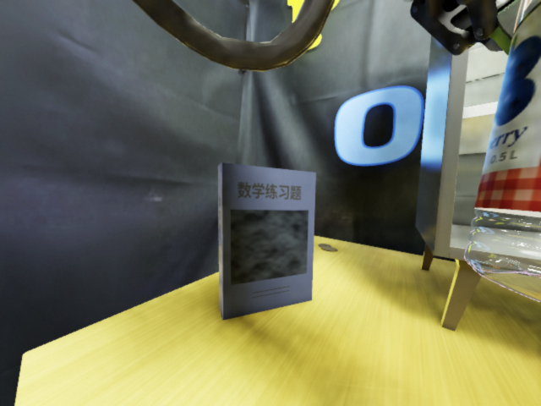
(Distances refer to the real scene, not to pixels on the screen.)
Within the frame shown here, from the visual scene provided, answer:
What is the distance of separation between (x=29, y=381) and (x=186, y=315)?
0.154 meters

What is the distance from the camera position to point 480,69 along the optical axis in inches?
16.08

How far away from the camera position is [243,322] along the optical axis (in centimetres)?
26.6

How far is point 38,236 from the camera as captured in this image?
508mm

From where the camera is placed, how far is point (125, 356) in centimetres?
20.8

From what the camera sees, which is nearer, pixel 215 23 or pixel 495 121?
pixel 495 121

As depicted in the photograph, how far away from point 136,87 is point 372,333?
1010 mm

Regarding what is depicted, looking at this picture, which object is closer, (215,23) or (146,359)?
(146,359)

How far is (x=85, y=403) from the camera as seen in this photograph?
0.162 m

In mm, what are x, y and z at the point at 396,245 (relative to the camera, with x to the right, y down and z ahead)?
(511, 173, 684)

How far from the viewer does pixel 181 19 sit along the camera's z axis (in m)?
0.122

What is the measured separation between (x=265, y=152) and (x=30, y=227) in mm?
897

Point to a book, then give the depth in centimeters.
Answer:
(282, 263), 29.9 centimeters

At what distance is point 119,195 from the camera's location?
63.6 cm

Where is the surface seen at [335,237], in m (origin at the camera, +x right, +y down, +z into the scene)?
(0.306, 0.162, 0.801)

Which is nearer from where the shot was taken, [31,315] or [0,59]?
[0,59]

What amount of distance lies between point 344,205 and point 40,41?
1.149 metres

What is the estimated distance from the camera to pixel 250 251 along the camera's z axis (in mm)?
277
